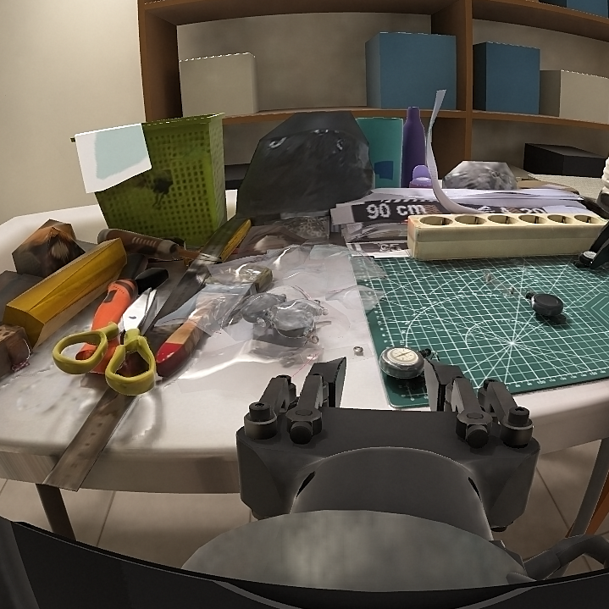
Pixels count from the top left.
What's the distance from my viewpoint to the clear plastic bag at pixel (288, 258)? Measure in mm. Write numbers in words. Four hundred eighty-seven millimetres.
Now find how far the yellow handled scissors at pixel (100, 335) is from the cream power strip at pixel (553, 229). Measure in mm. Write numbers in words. Five hundred six millimetres.
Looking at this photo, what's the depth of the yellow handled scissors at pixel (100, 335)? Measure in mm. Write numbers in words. Three hundred nine millimetres.
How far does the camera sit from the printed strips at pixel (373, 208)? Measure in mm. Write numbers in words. Five hundred forty-seven millimetres.
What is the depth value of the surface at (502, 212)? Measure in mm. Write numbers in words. Five hundred fifty millimetres.
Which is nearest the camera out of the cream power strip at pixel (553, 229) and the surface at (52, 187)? The cream power strip at pixel (553, 229).
